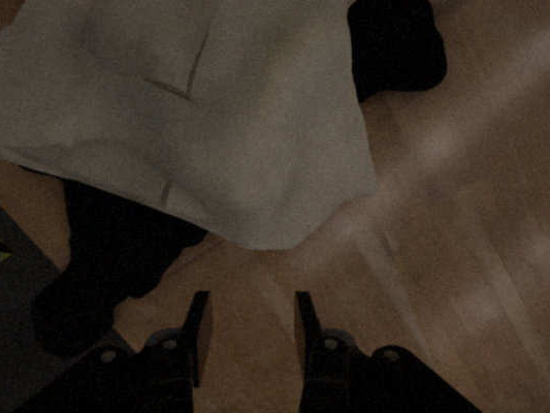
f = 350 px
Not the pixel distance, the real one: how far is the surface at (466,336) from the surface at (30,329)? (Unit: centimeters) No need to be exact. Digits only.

178

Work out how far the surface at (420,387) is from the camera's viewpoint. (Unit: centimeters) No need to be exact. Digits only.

10

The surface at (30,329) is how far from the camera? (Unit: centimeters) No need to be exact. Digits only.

154

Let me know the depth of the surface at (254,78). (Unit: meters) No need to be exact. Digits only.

0.25

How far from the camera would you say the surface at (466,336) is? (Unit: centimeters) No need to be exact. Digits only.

46

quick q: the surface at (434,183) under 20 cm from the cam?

no

